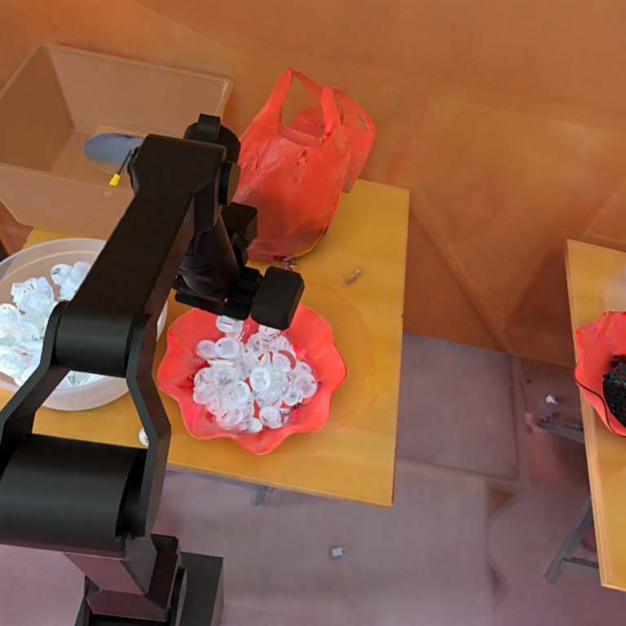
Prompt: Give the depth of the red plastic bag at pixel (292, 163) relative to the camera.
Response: 75.6 cm

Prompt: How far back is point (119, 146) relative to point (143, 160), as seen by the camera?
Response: 54.2 cm

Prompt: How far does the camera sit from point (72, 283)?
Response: 71.9 cm

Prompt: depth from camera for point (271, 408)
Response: 67.5 cm

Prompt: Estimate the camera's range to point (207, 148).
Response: 41.2 cm

